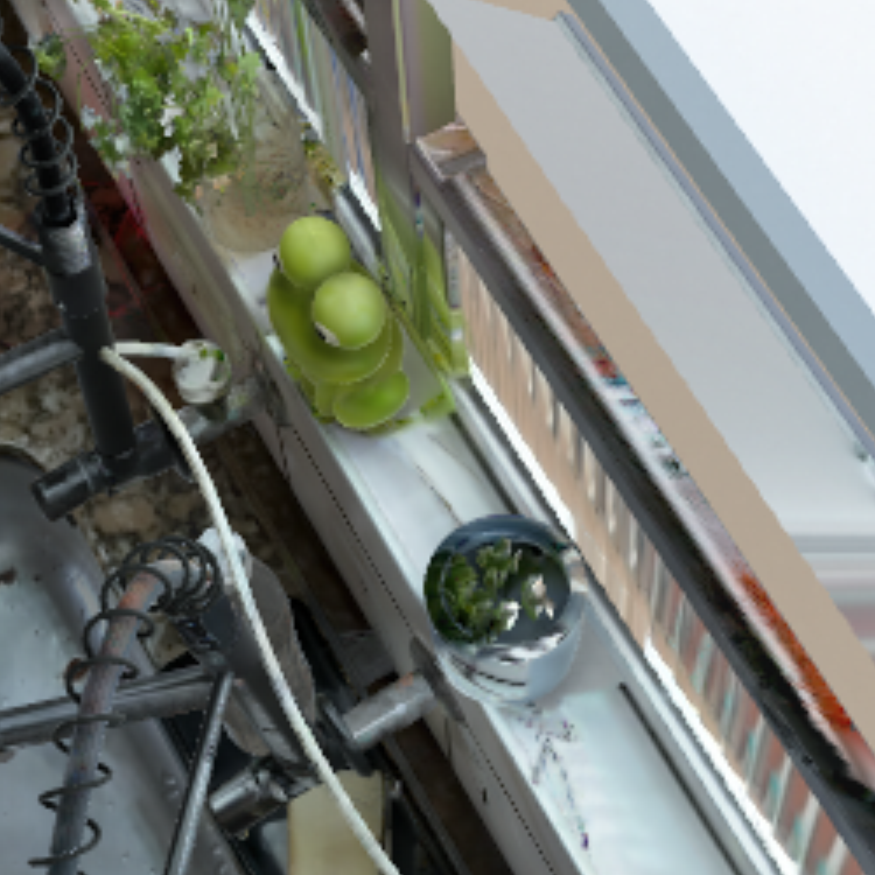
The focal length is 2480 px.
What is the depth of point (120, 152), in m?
1.230
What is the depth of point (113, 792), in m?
1.603
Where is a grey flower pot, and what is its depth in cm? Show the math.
Pixel: (519, 582)
Opposite edges: (505, 514), (505, 707)
Size in pixels = 707 - 514 = 193 px
True size ~ 9.2 cm
Depth = focal length * true size / size in pixels = 2480 * 9.2 / 193 = 118.2 cm
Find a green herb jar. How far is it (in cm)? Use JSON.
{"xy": [229, 176], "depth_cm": 123.8}
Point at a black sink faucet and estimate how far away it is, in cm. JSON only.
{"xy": [208, 628], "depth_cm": 104.7}
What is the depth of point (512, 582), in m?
1.164
